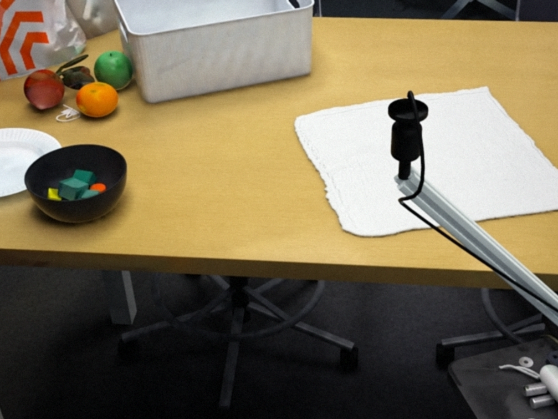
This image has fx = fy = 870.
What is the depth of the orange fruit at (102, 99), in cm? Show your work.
True size ≈ 8.2 cm
Edge pixels: (75, 99), (118, 99)
Apparent size = 118 − 75 = 43 px
Distance from the camera = focal length × true size ÷ apparent size = 870 × 8.2 ÷ 43 = 165.9 cm
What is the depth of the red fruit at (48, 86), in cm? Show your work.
True size ≈ 13.9 cm
Edge pixels: (24, 95), (90, 73)
Apparent size = √((90 − 24)² + (95 − 73)²) = 70 px
Distance from the camera = focal length × true size ÷ apparent size = 870 × 13.9 ÷ 70 = 172.8 cm
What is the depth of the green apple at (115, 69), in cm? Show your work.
True size ≈ 7.9 cm
Edge pixels: (95, 60), (131, 77)
Apparent size = √((131 − 95)² + (77 − 60)²) = 40 px
Distance from the camera = focal length × true size ÷ apparent size = 870 × 7.9 ÷ 40 = 171.8 cm
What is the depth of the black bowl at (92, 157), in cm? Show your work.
True size ≈ 16.8 cm
Edge pixels: (24, 183), (125, 183)
Apparent size = 125 − 24 = 101 px
Distance from the camera = focal length × true size ÷ apparent size = 870 × 16.8 ÷ 101 = 144.7 cm
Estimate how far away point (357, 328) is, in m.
2.662
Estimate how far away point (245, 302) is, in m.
2.547
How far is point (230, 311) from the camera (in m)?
2.735
